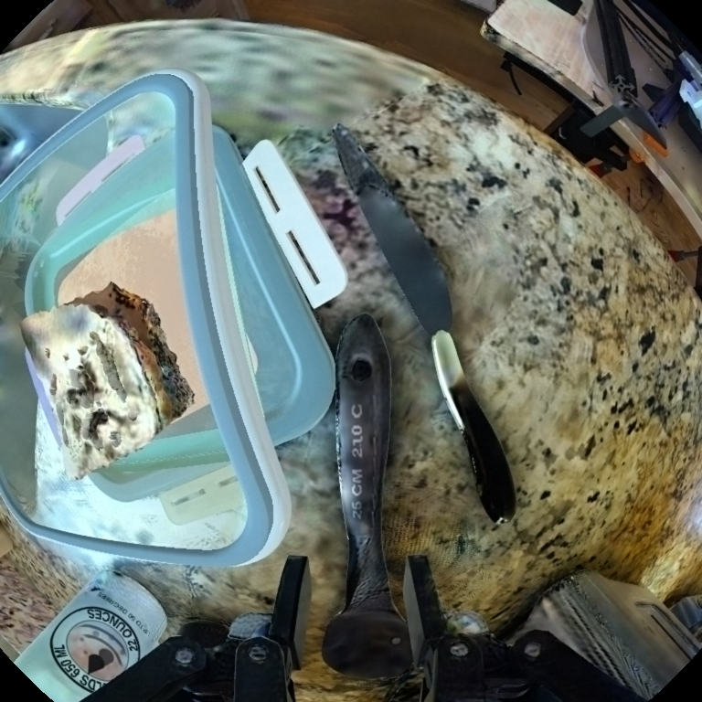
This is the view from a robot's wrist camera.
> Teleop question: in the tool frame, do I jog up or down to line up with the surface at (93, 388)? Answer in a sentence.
In the gripper frame, the vertical direction toward the surface at (93, 388) is up.
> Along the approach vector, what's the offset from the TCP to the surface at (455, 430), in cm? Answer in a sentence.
The forward distance from the fingertips along the approach axis to the surface at (455, 430) is 5.3cm.
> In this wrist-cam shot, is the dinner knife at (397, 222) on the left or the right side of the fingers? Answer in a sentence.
In this image, the dinner knife at (397, 222) sits on the gripper's right.
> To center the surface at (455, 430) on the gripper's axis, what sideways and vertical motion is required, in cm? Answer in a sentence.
To center the surface at (455, 430) on the tool axis, the gripper moves 4.8cm to the right and 3.7cm up.
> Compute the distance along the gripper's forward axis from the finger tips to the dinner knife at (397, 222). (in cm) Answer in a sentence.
Depth-wise, along the approach, the dinner knife at (397, 222) lies in front of the fingers by 5.2cm.
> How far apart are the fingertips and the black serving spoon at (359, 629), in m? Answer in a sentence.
The distance separating the black serving spoon at (359, 629) from the fingertips is 0.124m.
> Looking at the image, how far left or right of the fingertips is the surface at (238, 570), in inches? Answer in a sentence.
The side-to-side move that centers the gripper on the surface at (238, 570) is 2.8in to the left.
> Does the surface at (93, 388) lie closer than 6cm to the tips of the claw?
Nope.
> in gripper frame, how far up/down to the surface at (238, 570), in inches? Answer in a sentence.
The up/down move of the end effector in its own frame that lines it up with the surface at (238, 570) is 2.4in down.
